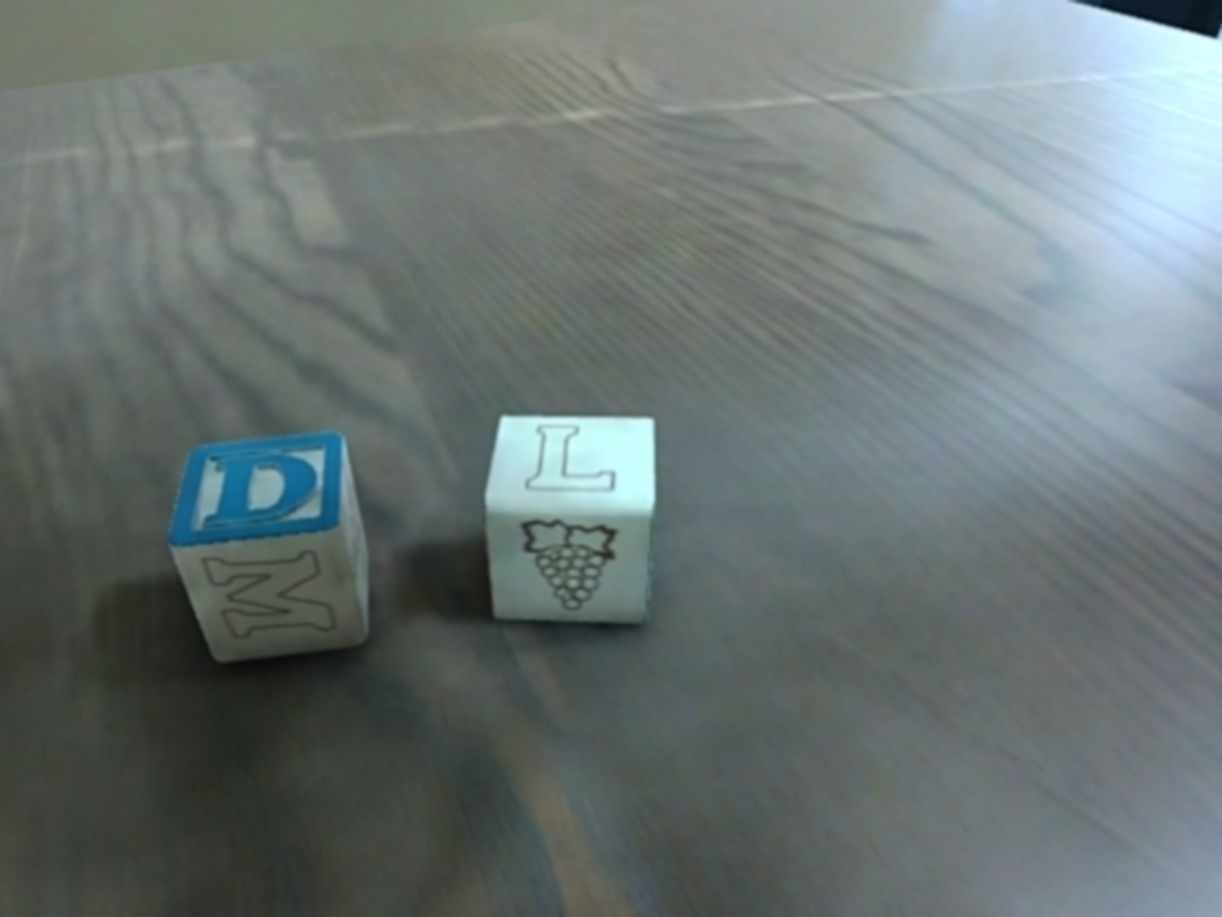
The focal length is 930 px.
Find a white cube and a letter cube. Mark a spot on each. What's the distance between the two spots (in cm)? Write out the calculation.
White cube: at (574, 531), depth ≈ 16.8 cm
Letter cube: at (292, 531), depth ≈ 16.2 cm
Difference across the image ≈ 4.9 cm
Depth difference = 16.8 − 16.2 = 0.6 cm
Total distance = √(difference across the image² + depth difference²) = √(4.9² + 0.6²) = 4.9 cm
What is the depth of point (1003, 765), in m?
0.156
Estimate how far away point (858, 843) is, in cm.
14.6
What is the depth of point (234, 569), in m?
0.165
